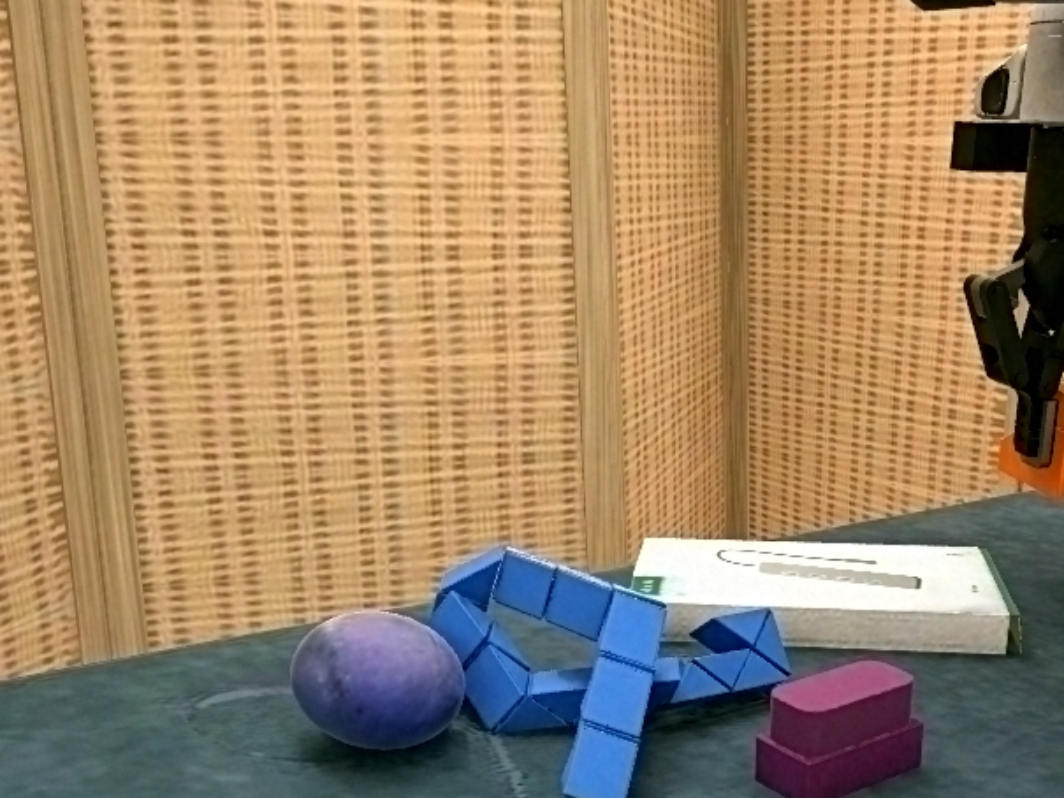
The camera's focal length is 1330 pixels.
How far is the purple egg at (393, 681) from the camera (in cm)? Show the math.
Physical size ≈ 7.0 cm
Edge pixels: (290, 681), (464, 681)
Size in pixels = 464 − 290 = 174 px
Distance from the camera = focal length × physical size / size in pixels = 1330 × 7.0 / 174 = 53.5 cm
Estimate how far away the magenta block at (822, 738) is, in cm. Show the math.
Physical size ≈ 6.5 cm
Edge pixels: (756, 760), (910, 709)
Size in pixels = √((910 − 756)² + (760 − 709)²) = 162 px
Distance from the camera = focal length × physical size / size in pixels = 1330 × 6.5 / 162 = 53.4 cm
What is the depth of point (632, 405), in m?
1.431
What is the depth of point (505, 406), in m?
1.325
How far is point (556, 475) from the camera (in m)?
1.364
